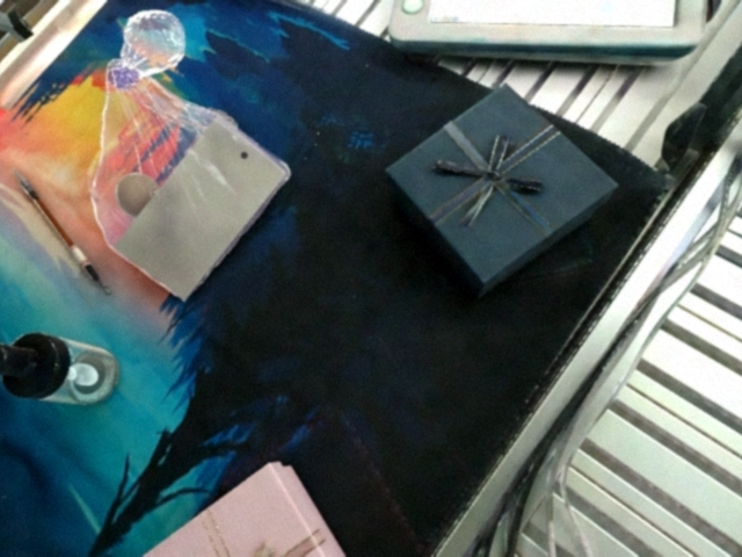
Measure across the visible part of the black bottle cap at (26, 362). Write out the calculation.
Real size ~ 6.3 cm
Edges: (26, 334), (26, 398)
Apparent size = 398 - 334 = 64 px
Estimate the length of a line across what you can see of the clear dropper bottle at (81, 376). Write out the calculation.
Real size ~ 6.3 cm
Edges: (74, 403), (90, 346)
Apparent size = sqrt((90 - 74)**2 + (403 - 346)**2) = 59 px
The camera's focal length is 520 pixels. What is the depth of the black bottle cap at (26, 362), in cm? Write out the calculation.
Depth = focal length * real size / apparent size = 520 * 6.3 / 64 = 51.2 cm
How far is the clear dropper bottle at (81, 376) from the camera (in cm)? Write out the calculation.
Depth = focal length * real size / apparent size = 520 * 6.3 / 59 = 55.5 cm
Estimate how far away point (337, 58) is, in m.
0.665
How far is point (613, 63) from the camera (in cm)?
57.2
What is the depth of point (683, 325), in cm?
42.3
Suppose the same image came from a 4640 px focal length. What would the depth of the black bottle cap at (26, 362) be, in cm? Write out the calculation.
Depth = focal length * real size / apparent size = 4640 * 6.3 / 64 = 456.8 cm
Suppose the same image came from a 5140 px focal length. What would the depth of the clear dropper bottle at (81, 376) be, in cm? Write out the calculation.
Depth = focal length * real size / apparent size = 5140 * 6.3 / 59 = 548.8 cm
